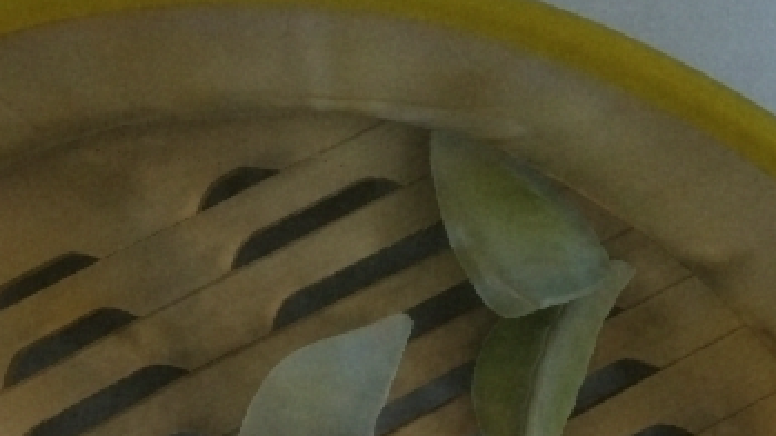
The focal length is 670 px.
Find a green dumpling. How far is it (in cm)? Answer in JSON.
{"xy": [534, 228], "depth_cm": 11.5}
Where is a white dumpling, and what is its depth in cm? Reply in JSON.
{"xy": [303, 403], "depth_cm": 9.1}
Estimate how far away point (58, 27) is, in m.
0.099
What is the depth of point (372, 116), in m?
0.137
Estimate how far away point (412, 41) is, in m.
0.104
